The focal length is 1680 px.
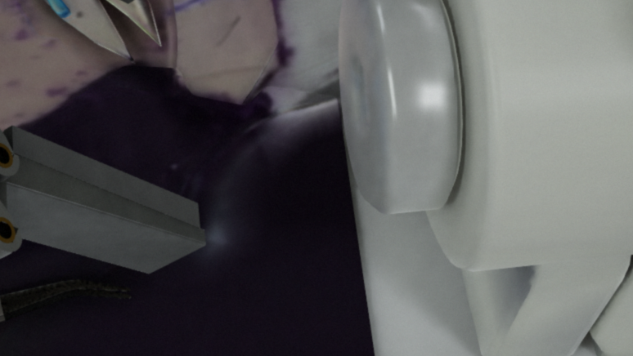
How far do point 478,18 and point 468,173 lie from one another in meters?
0.04

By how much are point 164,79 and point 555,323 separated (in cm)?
16.1

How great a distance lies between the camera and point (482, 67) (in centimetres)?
41.5

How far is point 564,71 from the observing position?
0.41 m

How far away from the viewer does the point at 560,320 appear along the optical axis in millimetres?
500

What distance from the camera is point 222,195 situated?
555 millimetres

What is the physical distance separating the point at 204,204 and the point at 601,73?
0.580 ft

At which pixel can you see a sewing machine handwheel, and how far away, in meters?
[419, 77], 0.428 meters

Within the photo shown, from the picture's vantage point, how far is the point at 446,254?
1.550ft

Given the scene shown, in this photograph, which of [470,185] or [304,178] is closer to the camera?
[470,185]

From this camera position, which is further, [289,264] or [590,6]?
[289,264]

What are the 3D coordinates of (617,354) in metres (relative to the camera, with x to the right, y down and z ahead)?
(0.097, 0.057, 0.540)

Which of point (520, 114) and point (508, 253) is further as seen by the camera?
point (508, 253)

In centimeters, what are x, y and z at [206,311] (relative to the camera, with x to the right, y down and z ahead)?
(-3.5, 4.3, 53.6)

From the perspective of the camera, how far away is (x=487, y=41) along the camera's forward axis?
0.41 meters

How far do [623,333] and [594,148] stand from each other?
0.387ft

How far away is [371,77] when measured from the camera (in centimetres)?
43.7

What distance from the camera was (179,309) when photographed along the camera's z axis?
0.54 metres
